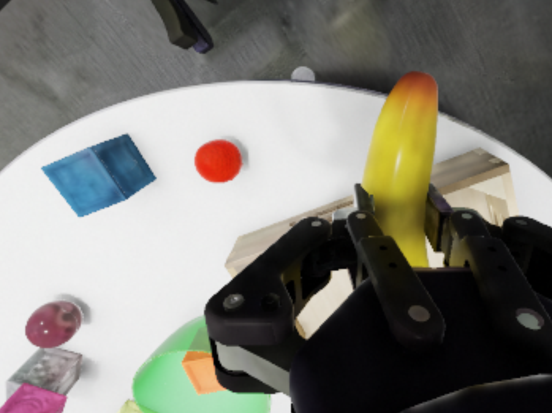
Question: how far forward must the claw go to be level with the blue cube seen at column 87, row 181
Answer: 9.1 cm.

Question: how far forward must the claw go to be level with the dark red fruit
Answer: 9.7 cm.

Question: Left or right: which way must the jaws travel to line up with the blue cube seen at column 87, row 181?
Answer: Left.

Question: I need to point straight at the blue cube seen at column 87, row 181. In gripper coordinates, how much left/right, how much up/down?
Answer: Left 25.3 cm, then down 2.8 cm.

